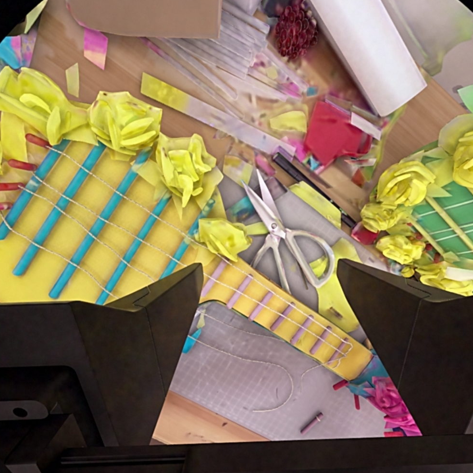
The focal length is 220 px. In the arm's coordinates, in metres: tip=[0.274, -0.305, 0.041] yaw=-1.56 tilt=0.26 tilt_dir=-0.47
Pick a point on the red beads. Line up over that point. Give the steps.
Red beads: at (293, 27)
Where the gripper would land: (249, 244)
Offset right in the picture ≈ 0.064 m
Offset up in the picture ≈ 0.244 m
Picture right, in the arm's axes = (cos(yaw), sin(yaw)) = (cos(-1.56), sin(-1.56)) = (0.011, -1.000)
Picture up, in the arm's axes = (-sin(yaw), cos(yaw)) = (1.000, 0.011)
Move = offset right × picture right + offset up × picture up = 0.064 × (0.011, -1.000) + 0.244 × (1.000, 0.011) = (0.245, -0.061) m
Target = tip + move = (0.274, -0.305) + (0.245, -0.061) = (0.519, -0.366) m
Length of the move = √(0.245² + (-0.061)²) = 0.252 m
Lined up before the move (within 0.02 m)? 0.252 ≥ 0.02, so no
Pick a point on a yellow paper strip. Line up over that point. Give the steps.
Yellow paper strip: at (321, 203)
Where the gripper would land: (249, 244)
Offset right in the picture ≈ 0.097 m
Offset up in the picture ≈ 0.042 m
Picture right, in the arm's axes = (cos(yaw), sin(yaw)) = (cos(-1.56), sin(-1.56)) = (0.011, -1.000)
Picture up, in the arm's axes = (-sin(yaw), cos(yaw)) = (1.000, 0.011)
Move = offset right × picture right + offset up × picture up = 0.097 × (0.011, -1.000) + 0.042 × (1.000, 0.011) = (0.043, -0.097) m
Target = tip + move = (0.274, -0.305) + (0.043, -0.097) = (0.317, -0.402) m
Length of the move = √(0.043² + (-0.097)²) = 0.106 m
Lined up before the move (within 0.02 m)? 0.106 ≥ 0.02, so no
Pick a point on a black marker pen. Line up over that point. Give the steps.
Black marker pen: at (352, 222)
Where the gripper would land: (249, 244)
Offset right in the picture ≈ 0.139 m
Offset up in the picture ≈ 0.016 m
Picture right, in the arm's axes = (cos(yaw), sin(yaw)) = (cos(-1.56), sin(-1.56)) = (0.011, -1.000)
Picture up, in the arm's axes = (-sin(yaw), cos(yaw)) = (1.000, 0.011)
Move = offset right × picture right + offset up × picture up = 0.139 × (0.011, -1.000) + 0.016 × (1.000, 0.011) = (0.018, -0.139) m
Target = tip + move = (0.274, -0.305) + (0.018, -0.139) = (0.292, -0.444) m
Length of the move = √(0.018² + (-0.139)²) = 0.140 m
Lined up before the move (within 0.02 m)? 0.140 ≥ 0.02, so no
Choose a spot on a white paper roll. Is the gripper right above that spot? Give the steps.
White paper roll: at (342, 2)
Where the gripper would land: (249, 244)
Offset right in the picture ≈ 0.106 m
Offset up in the picture ≈ 0.246 m
Picture right, in the arm's axes = (cos(yaw), sin(yaw)) = (cos(-1.56), sin(-1.56)) = (0.011, -1.000)
Picture up, in the arm's axes = (-sin(yaw), cos(yaw)) = (1.000, 0.011)
Move = offset right × picture right + offset up × picture up = 0.106 × (0.011, -1.000) + 0.246 × (1.000, 0.011) = (0.247, -0.103) m
Target = tip + move = (0.274, -0.305) + (0.247, -0.103) = (0.521, -0.408) m
Length of the move = √(0.247² + (-0.103)²) = 0.268 m
Lined up (within 0.02 m)? 0.268 ≥ 0.02, so no
